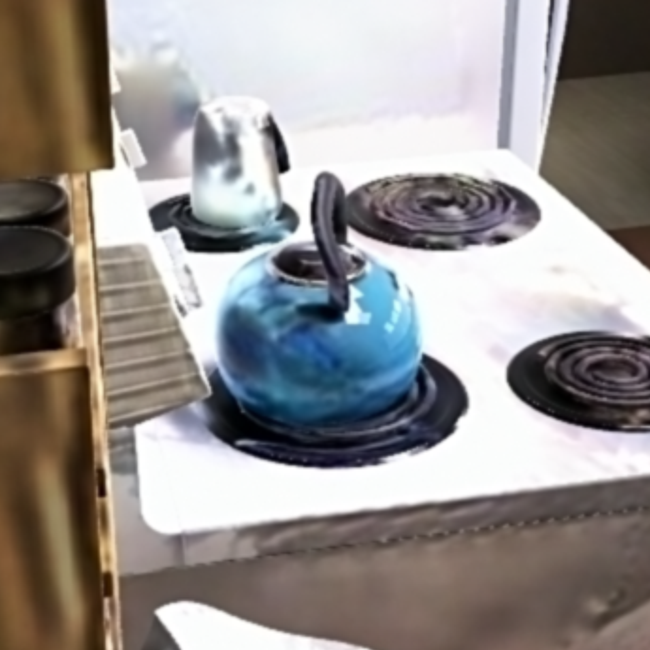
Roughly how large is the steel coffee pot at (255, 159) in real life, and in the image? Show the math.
True size ~ 15.2 cm
Opposite edges: (240, 96), (240, 227)
Apparent size = 227 - 96 = 131 px
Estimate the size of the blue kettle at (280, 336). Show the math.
True size ~ 18.1 cm
Opposite edges: (220, 376), (391, 265)
Apparent size = sqrt((391 - 220)**2 + (376 - 265)**2) = 204 px
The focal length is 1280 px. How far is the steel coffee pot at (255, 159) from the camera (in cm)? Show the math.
Depth = focal length * true size / apparent size = 1280 * 15.2 / 131 = 148.5 cm
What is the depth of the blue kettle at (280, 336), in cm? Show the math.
Depth = focal length * true size / apparent size = 1280 * 18.1 / 204 = 113.6 cm
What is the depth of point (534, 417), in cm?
110.9
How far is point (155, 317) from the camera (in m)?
0.90
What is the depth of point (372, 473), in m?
1.04
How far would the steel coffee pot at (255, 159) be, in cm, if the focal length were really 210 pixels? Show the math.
Depth = focal length * true size / apparent size = 210 * 15.2 / 131 = 24.4 cm
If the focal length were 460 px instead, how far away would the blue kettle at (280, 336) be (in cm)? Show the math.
Depth = focal length * true size / apparent size = 460 * 18.1 / 204 = 40.8 cm
